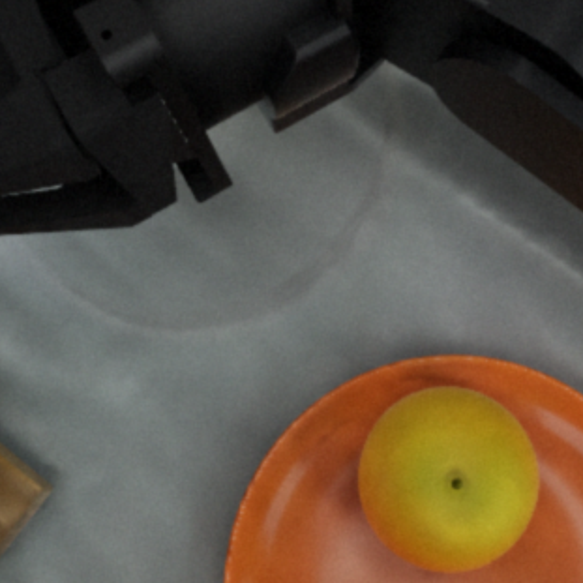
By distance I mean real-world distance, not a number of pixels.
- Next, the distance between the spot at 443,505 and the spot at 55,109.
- 20.4 cm.
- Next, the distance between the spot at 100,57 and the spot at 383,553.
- 26.4 cm.
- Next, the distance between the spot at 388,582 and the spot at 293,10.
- 25.7 cm.
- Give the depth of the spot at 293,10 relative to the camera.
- 20.9 cm.
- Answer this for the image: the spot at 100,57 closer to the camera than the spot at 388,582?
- Yes.
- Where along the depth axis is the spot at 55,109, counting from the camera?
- 19.2 cm.
